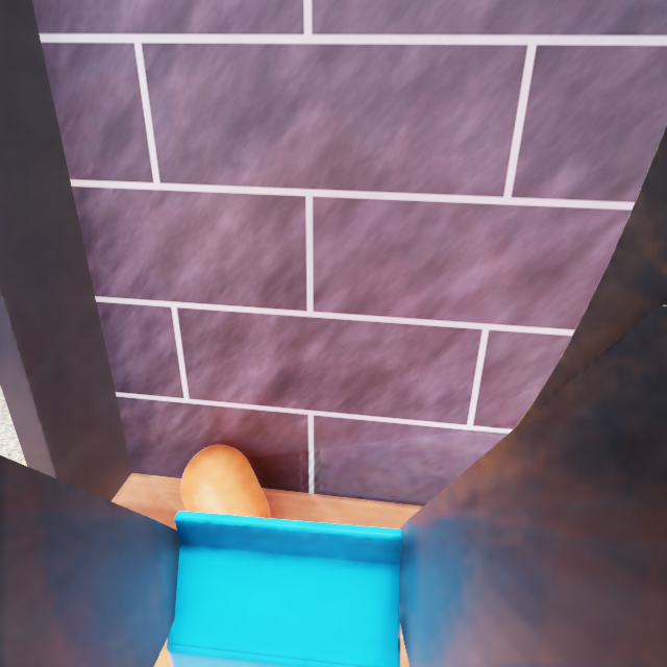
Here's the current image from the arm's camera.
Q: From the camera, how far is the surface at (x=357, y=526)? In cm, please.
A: 9.2
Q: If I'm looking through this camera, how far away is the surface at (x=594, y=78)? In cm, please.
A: 14.9
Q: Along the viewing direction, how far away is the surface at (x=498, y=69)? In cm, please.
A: 15.2
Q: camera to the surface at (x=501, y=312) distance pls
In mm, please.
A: 185
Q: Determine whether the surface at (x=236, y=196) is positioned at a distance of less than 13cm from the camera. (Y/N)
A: N
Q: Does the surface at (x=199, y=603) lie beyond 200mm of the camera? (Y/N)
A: N
